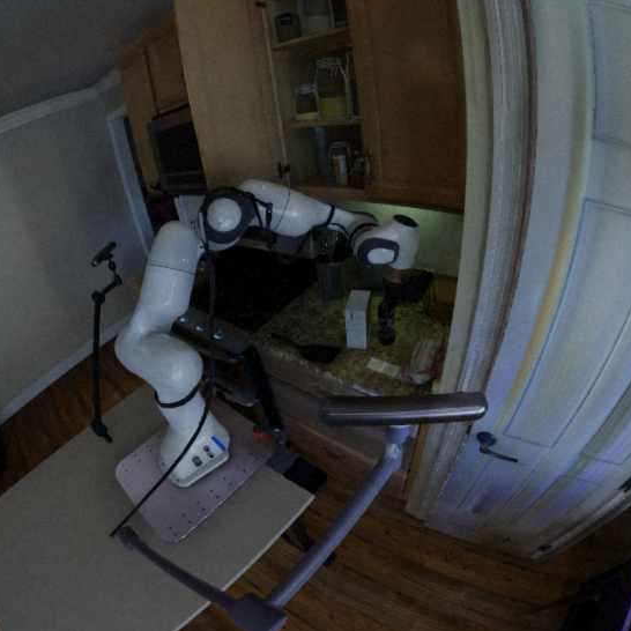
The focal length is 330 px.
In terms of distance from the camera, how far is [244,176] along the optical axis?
100.5 centimetres

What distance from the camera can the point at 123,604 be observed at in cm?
45.9

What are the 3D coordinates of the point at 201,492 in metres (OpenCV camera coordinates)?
(-0.289, 0.458, 0.724)

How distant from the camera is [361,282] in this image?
1.54 m

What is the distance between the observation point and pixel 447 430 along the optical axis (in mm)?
923

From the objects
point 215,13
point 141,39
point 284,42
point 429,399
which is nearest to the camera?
point 429,399

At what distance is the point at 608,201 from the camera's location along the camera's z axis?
362mm

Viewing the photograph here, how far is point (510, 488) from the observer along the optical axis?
86.3 cm

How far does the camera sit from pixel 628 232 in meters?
0.36

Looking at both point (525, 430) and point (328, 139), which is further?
point (328, 139)

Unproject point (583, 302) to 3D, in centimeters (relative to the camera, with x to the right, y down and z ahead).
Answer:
(50.7, -2.0, 47.6)

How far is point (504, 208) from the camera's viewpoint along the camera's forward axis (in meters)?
0.51

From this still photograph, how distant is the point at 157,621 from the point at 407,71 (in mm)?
1501

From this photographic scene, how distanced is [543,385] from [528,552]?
1.15 metres

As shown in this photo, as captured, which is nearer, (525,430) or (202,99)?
(525,430)

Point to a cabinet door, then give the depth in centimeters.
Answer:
(246, 146), 97.0 centimeters

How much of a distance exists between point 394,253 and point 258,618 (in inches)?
30.82

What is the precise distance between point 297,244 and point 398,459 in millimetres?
1285

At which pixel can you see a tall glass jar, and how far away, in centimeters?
[333,91], 90.7 centimeters
